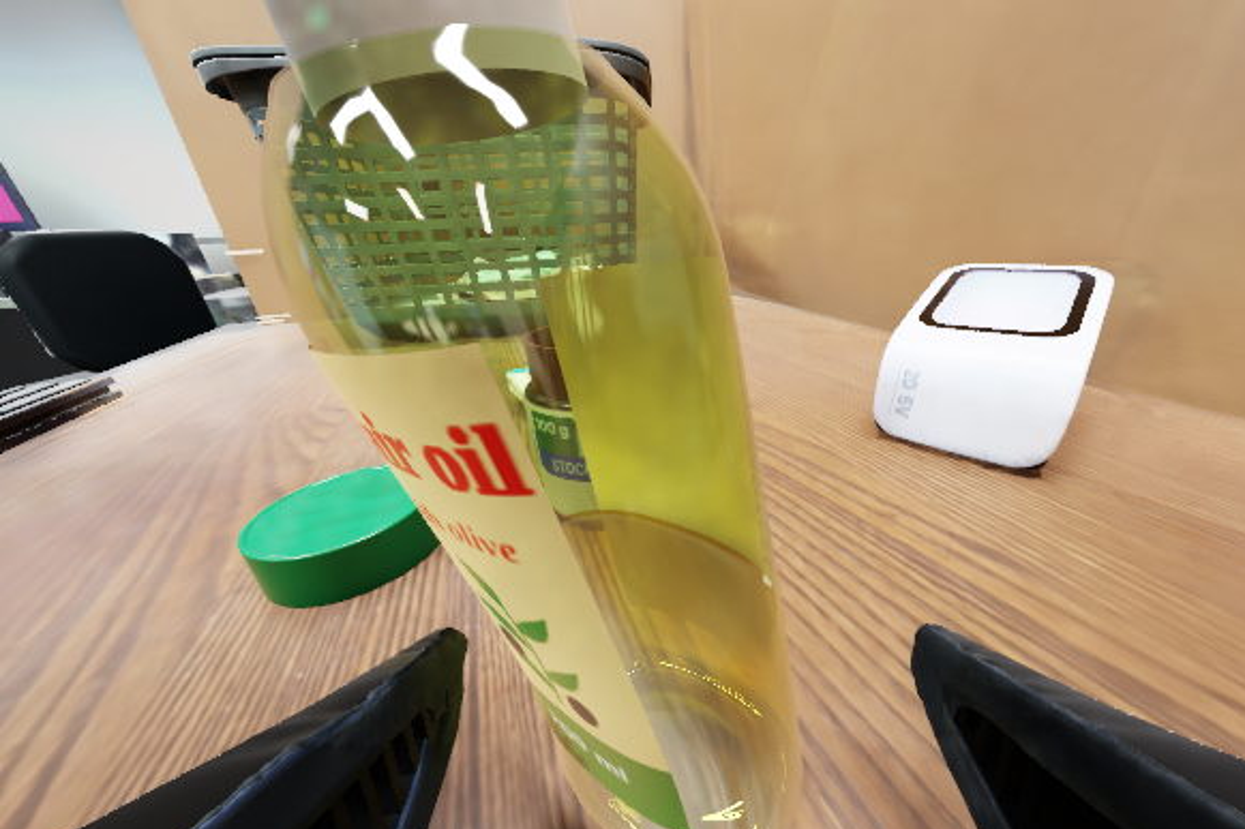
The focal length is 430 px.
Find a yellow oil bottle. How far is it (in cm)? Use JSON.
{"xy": [517, 281], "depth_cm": 3.4}
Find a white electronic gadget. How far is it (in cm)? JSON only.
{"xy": [984, 388], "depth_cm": 21.8}
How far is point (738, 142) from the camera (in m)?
0.68
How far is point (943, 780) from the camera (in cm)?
10.4
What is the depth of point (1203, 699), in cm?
11.8
